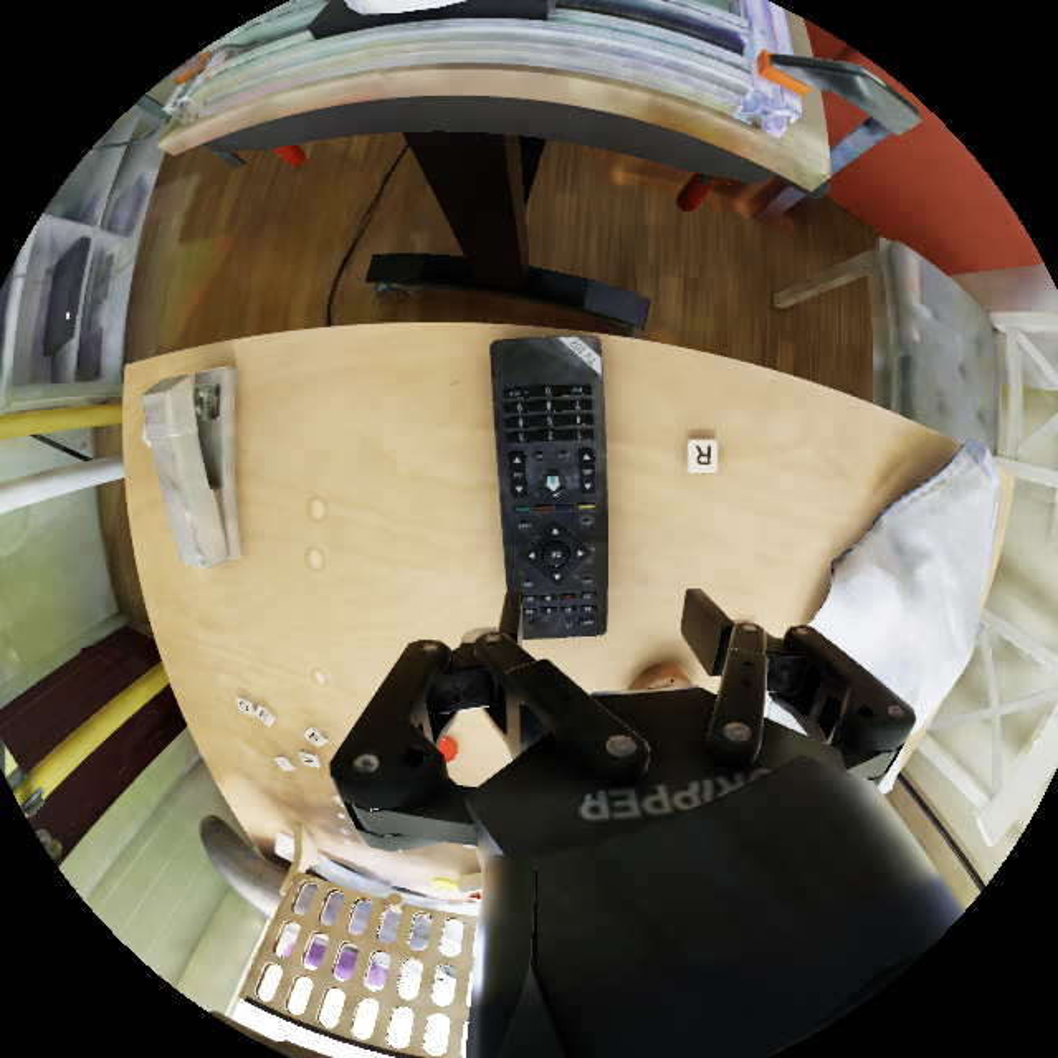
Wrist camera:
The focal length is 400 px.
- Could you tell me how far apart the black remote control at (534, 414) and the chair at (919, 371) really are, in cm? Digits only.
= 71.5
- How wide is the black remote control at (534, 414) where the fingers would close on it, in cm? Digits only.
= 5.4
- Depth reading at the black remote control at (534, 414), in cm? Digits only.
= 18.6
